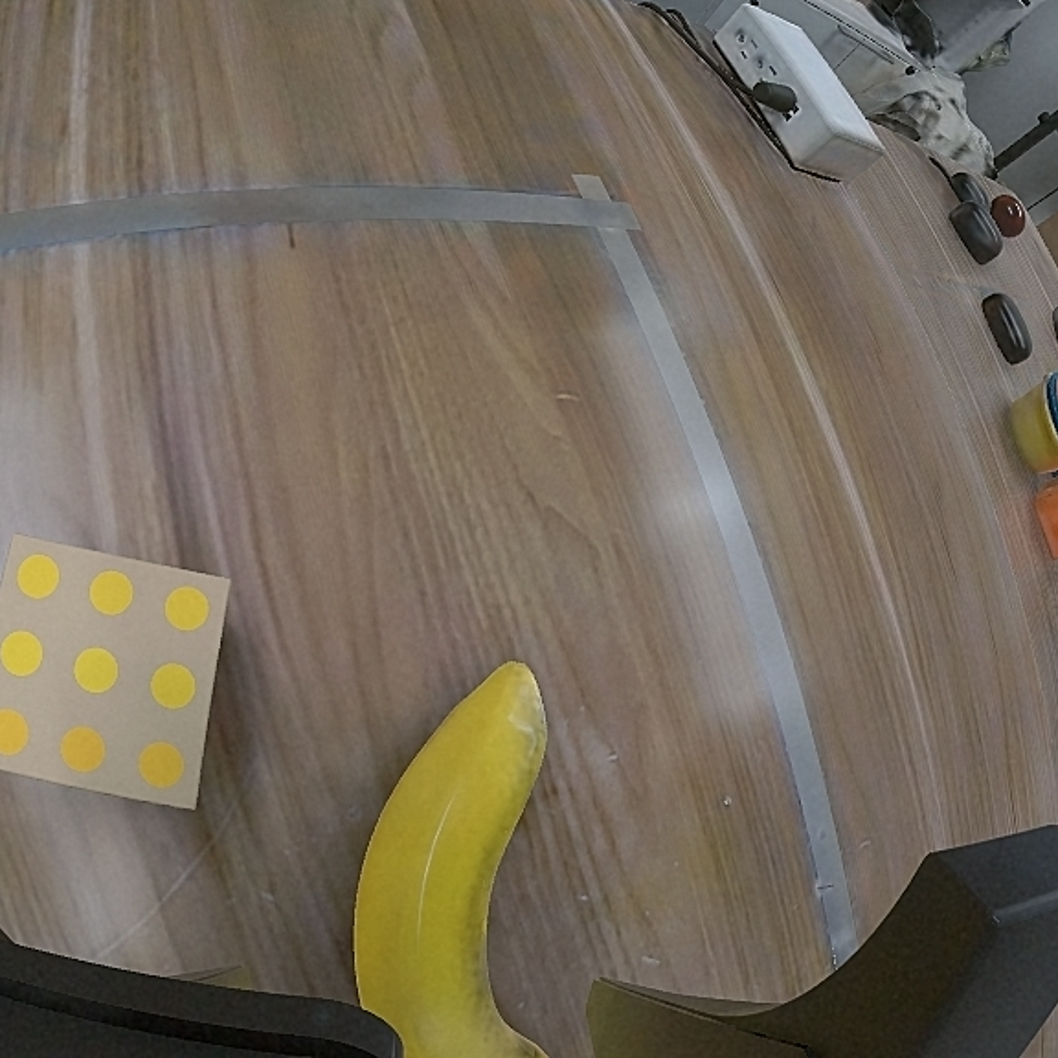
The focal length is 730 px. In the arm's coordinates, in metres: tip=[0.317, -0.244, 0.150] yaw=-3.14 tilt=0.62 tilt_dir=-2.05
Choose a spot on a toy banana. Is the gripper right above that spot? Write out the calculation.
Toy banana: at (436, 921)
Spot straight below the gripper: (356, 930)
Gap right in the image ≈ 0.018 m
Gap up in the image ≈ 0.006 m
Image right, in the arm's axes = (cos(yaw), sin(yaw)) = (cos(-3.14), sin(-3.14)) = (-1.000, -0.002)
Image up, in the arm's axes = (-sin(yaw), cos(yaw)) = (0.002, -1.000)
Move = gap right * image right + gap up * image up = 0.018 * (-1.000, -0.002) + 0.006 * (0.002, -1.000) = (-0.018, -0.006) m
New position = tip + move = (0.317, -0.244) + (-0.018, -0.006) = (0.299, -0.250) m
Distance to move = sqrt((-0.018)^2 + (-0.006)^2) = 0.019 m
Lined up (within 0.02 m)? 0.019 < 0.02, so yes
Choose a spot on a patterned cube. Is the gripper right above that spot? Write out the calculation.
Patterned cube: at (92, 684)
Spot straight below the gripper: (356, 930)
Gap right in the image ≈ -0.075 m
Gap up in the image ≈ 0.064 m
Image right, in the arm's axes = (cos(yaw), sin(yaw)) = (cos(-3.14), sin(-3.14)) = (-1.000, -0.002)
Image up, in the arm's axes = (-sin(yaw), cos(yaw)) = (0.002, -1.000)
Move = gap right * image right + gap up * image up = -0.075 * (-1.000, -0.002) + 0.064 * (0.002, -1.000) = (0.075, -0.064) m
New position = tip + move = (0.317, -0.244) + (0.075, -0.064) = (0.392, -0.308) m
Distance to move = sqrt(0.075^2 + (-0.064)^2) = 0.099 m
Lined up (within 0.02 m)? 0.099 >= 0.02, so no
